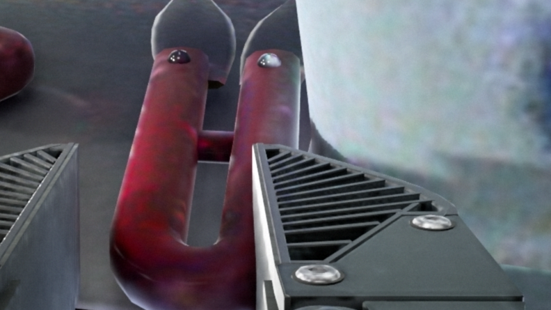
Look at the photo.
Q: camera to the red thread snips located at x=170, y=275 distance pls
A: about 6.1 in
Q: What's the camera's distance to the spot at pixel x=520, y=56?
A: about 6.7 in
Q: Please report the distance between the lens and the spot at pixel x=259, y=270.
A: about 5.7 in
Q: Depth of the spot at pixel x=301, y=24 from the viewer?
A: about 7.5 in
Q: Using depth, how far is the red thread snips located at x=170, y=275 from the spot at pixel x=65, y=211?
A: about 0.7 in
